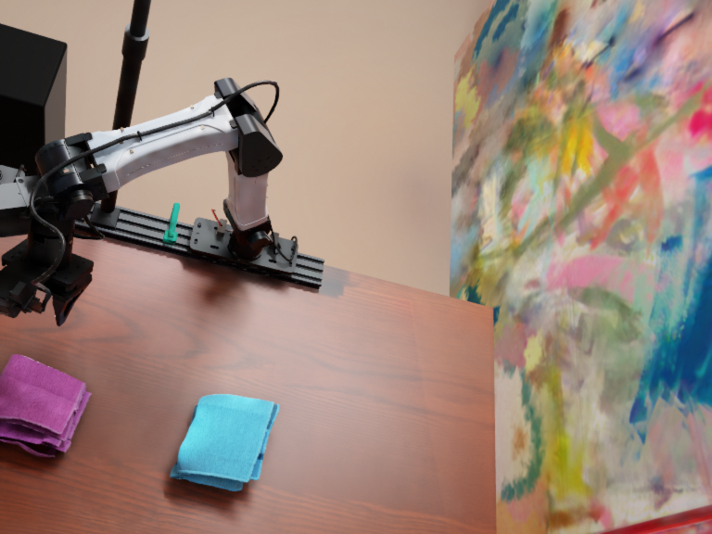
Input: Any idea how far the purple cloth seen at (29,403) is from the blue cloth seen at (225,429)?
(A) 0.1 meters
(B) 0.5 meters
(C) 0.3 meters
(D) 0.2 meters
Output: (C)
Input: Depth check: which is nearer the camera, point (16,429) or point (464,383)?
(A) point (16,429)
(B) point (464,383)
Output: (A)
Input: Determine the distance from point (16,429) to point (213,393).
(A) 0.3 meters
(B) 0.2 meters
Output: (A)
